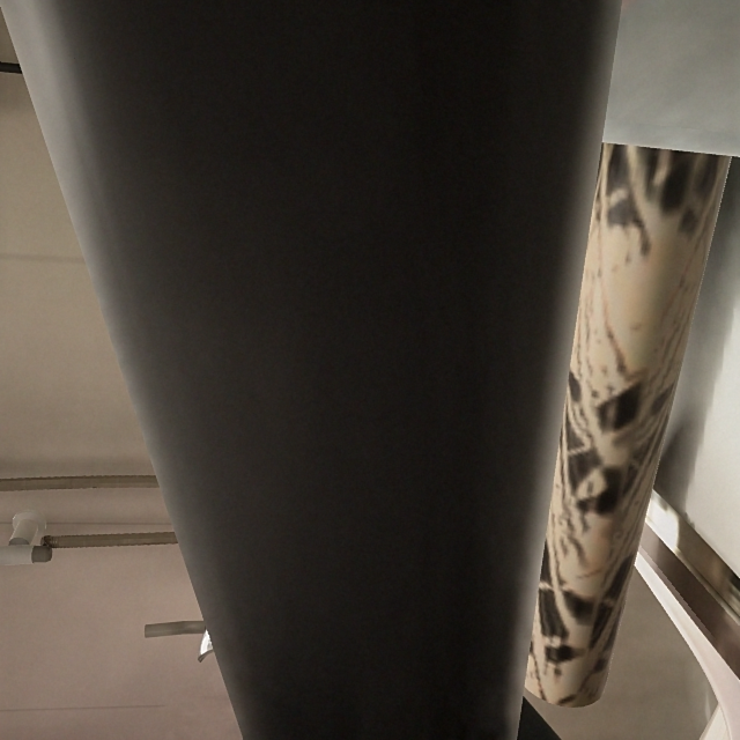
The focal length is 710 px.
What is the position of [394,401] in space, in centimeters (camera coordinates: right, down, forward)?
(0.1, 0.1, 2.9)

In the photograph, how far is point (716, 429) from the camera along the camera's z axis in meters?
0.276

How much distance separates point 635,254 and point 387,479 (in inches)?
9.83

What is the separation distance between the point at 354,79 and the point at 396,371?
0.037 feet

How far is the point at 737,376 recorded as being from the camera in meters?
0.265

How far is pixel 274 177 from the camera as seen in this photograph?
0.024m

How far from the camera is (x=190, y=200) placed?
0.025 metres

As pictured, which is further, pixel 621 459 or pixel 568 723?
pixel 568 723

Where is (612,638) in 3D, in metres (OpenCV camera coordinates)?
(0.110, 0.122, 0.323)

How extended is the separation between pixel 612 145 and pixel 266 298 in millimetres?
260

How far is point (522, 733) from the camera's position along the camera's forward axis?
0.081 metres

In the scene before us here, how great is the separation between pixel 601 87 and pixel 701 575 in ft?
1.161

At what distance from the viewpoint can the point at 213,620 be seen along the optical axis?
0.141 feet

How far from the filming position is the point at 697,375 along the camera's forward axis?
28.5 centimetres

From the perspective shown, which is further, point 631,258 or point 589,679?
point 589,679

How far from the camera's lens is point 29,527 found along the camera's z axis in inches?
31.14

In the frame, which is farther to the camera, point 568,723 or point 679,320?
point 568,723
